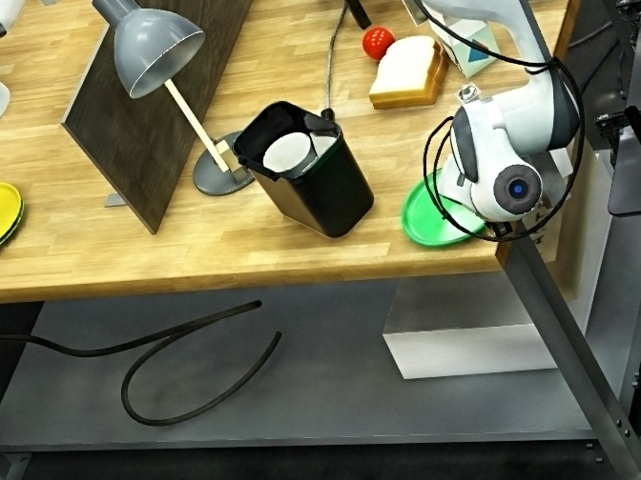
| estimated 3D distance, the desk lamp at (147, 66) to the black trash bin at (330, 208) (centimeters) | 39 |
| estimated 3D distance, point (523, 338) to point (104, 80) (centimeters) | 91 |
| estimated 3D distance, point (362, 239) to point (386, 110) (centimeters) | 29 |
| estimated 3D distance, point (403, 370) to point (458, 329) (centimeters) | 18 |
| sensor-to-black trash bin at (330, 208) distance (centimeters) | 350 |
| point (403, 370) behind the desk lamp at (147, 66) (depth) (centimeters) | 80 |
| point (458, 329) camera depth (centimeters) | 401 |
